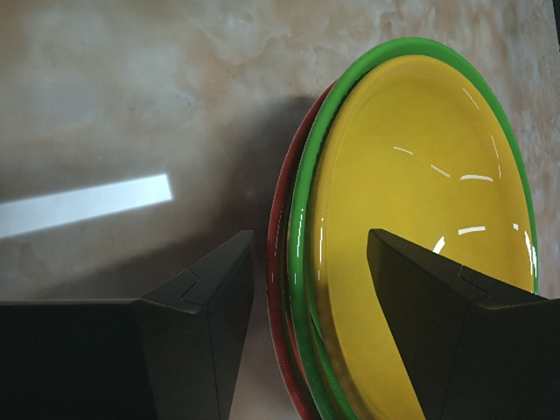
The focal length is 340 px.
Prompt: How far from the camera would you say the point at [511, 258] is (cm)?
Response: I'd say 17.2cm.

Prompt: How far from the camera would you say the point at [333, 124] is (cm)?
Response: I'd say 9.6cm.

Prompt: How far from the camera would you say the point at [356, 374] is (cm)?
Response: I'd say 12.5cm.

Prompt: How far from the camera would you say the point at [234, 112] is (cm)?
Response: I'd say 15.8cm.

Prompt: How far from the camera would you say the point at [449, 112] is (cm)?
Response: I'd say 15.5cm.

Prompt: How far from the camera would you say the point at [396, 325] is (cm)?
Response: I'd say 8.9cm.

